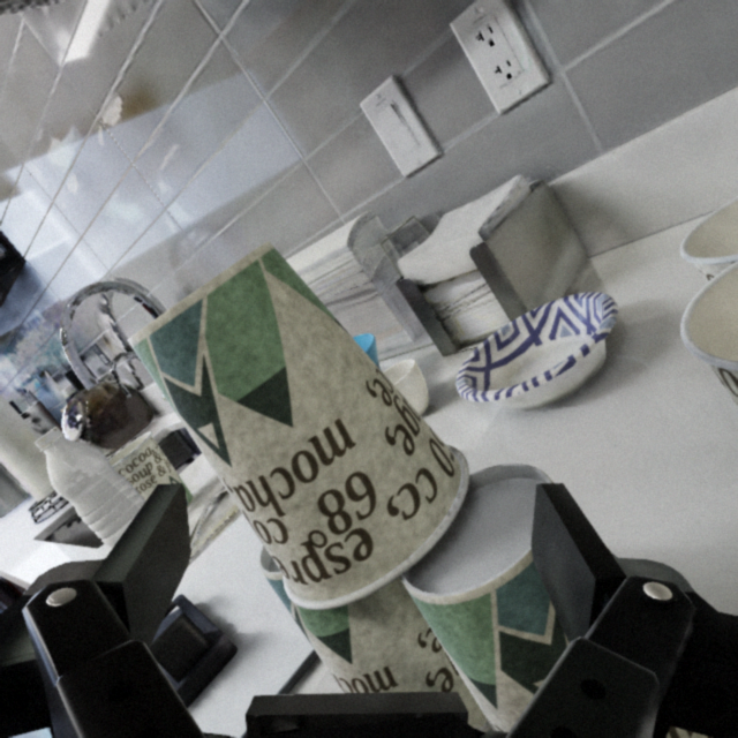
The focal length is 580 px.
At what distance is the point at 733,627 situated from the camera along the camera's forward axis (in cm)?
9.8

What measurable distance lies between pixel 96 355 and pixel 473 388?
167.8 cm

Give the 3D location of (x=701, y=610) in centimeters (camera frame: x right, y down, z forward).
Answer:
(5.8, 4.2, 10.1)

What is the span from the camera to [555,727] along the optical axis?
0.070 m

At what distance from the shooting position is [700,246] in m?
0.295

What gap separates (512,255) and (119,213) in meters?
1.005

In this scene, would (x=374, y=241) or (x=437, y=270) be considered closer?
(x=437, y=270)

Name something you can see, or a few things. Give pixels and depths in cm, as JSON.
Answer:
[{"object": "plastic bottle", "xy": [92, 472], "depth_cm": 66.9}, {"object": "patterned paper bowl", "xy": [548, 341], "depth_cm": 55.4}, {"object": "square napkin", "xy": [431, 266], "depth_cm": 65.7}, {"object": "napkin holder", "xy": [526, 257], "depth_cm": 62.6}, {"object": "coffee cup", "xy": [330, 521], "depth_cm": 19.3}]

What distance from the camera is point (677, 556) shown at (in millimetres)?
281

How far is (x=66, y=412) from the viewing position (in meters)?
1.731

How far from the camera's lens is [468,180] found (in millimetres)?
764

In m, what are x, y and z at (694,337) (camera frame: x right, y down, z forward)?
(0.122, -0.012, 0.219)

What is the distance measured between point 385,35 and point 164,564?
739mm

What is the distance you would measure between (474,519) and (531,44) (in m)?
0.592

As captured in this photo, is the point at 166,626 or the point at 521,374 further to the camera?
the point at 521,374

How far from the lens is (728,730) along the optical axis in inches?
3.71

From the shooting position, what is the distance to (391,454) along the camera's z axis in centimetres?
20.0

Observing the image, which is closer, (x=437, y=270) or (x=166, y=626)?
(x=166, y=626)
